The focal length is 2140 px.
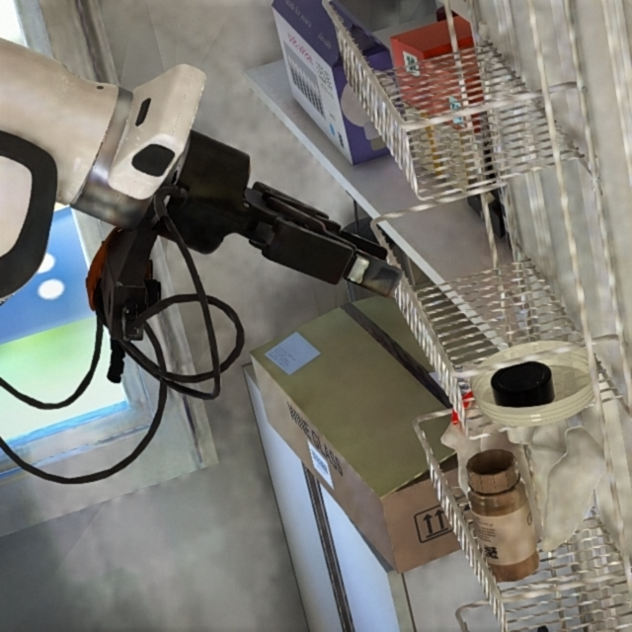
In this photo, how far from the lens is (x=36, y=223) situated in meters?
1.38

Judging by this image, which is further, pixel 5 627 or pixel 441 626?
pixel 5 627

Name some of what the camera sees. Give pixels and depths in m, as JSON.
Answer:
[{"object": "brown jar", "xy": [501, 541], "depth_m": 1.660}, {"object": "white door", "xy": [580, 163], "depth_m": 1.478}]

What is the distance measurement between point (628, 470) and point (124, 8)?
150.1 cm

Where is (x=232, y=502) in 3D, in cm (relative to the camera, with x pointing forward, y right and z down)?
(325.6, -12.7, 28.3)

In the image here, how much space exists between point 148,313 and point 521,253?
469 millimetres

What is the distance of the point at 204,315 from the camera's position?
135.3 cm

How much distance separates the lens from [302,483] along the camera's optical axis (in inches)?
117.66

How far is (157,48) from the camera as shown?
2.95 meters

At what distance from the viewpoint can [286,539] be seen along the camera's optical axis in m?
3.30

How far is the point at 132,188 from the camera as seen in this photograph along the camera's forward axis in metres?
1.41

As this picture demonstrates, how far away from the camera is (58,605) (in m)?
3.23

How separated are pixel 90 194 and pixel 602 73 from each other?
34.8 centimetres

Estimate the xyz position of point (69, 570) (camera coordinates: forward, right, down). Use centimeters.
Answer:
(321.6, -37.0, 38.2)

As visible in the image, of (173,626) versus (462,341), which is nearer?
(462,341)

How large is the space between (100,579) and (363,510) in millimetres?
740

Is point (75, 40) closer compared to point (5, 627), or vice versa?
point (75, 40)

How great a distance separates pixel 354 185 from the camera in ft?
8.43
